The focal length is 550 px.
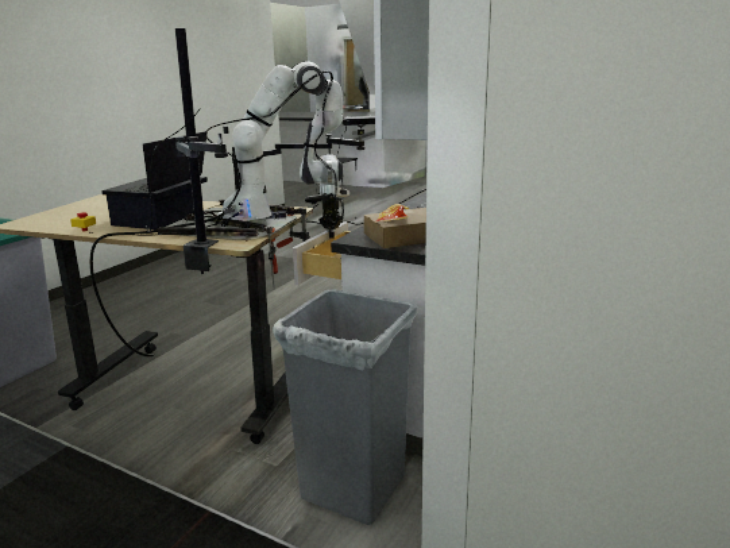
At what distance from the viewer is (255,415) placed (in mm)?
2378

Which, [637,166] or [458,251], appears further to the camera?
[458,251]

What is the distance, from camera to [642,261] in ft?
3.45

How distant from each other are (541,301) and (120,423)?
2.08 metres

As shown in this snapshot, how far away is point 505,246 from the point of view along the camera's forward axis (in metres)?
1.16

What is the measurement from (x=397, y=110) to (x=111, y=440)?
6.442 feet

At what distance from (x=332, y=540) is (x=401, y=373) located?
597 mm

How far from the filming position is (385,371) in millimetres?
1790

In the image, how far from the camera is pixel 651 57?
94.2cm

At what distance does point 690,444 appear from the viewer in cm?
112.3

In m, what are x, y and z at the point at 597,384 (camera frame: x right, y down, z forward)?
(0.478, 0.227, 1.169)

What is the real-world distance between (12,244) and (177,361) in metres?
1.01

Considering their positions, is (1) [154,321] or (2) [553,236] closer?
(2) [553,236]

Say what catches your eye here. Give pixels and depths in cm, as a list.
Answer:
- grey bin [373, 402]: 174.0 cm
- lined trash bin [321, 324]: 202.8 cm

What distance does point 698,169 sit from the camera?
3.164 feet

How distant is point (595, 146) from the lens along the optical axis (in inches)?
40.32

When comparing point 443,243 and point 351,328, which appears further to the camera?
point 351,328

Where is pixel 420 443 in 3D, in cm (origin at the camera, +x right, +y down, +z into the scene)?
(21.9, 67.7, 223.8)
